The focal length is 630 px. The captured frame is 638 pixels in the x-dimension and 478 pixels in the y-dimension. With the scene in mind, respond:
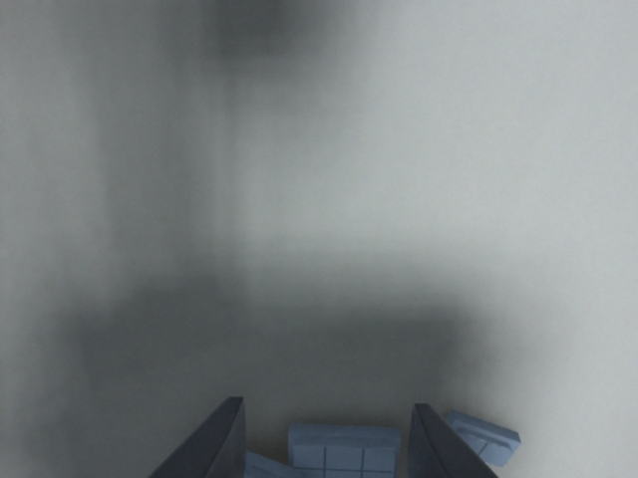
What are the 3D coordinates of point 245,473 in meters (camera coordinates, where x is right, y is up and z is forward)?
(-0.015, -0.050, 0.132)

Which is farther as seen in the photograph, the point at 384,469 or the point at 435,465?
the point at 384,469

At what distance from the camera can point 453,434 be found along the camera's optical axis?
9.6cm

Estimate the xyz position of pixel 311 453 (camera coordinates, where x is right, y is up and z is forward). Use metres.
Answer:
(-0.002, -0.045, 0.132)

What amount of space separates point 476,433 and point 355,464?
2.6 cm

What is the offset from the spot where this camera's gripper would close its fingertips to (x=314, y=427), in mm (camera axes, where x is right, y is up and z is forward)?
(-3, -6, 19)

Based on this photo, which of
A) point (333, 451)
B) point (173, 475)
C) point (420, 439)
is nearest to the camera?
point (173, 475)

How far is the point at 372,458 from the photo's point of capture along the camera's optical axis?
132mm

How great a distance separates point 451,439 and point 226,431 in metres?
0.03

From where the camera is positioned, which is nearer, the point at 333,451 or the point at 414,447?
the point at 414,447

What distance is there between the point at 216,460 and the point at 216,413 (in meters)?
0.01

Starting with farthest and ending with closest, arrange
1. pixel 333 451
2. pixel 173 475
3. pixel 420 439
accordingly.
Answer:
pixel 333 451 > pixel 420 439 > pixel 173 475

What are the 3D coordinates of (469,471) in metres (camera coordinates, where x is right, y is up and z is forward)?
(0.020, -0.031, 0.083)

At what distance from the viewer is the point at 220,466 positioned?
0.09m

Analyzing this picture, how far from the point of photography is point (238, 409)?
0.344ft

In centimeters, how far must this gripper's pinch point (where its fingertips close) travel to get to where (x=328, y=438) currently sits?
1.9

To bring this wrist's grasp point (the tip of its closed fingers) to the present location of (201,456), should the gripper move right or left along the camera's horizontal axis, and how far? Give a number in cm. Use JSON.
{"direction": "left", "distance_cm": 1.8}

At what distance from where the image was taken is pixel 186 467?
8.2cm

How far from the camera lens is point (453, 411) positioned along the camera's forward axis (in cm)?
13.1

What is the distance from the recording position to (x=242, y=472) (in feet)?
0.37

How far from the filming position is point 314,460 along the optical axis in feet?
0.44

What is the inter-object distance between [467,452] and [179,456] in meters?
0.04

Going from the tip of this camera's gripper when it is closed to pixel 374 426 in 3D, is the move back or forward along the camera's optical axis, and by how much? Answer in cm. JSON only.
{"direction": "forward", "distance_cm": 2.0}

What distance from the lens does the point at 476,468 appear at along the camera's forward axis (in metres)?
0.08

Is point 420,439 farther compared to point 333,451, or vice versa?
point 333,451

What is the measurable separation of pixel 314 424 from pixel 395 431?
0.68 inches

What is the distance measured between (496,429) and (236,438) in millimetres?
59
